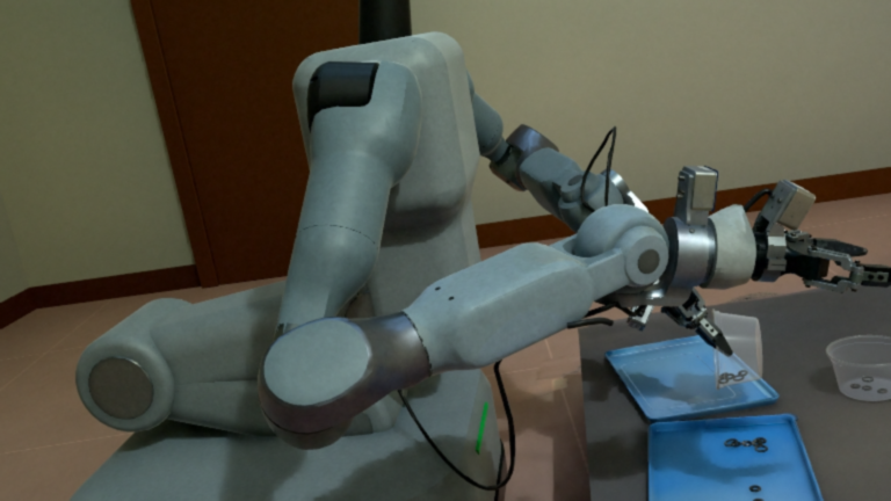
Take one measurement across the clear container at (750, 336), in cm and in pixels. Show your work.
Real size ≈ 10.2 cm
Opposite edges: (736, 314), (738, 383)
Size in the image = sqrt((738 - 736)^2 + (383 - 314)^2) = 69 px
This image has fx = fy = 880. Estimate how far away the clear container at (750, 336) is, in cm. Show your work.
Depth = focal length * real size / size in the image = 880 * 10.2 / 69 = 130.1 cm
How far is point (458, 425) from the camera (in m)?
1.271
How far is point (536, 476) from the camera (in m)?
1.590
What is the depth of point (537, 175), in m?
1.449
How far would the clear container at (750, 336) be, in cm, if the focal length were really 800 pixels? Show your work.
Depth = focal length * real size / size in the image = 800 * 10.2 / 69 = 118.3 cm
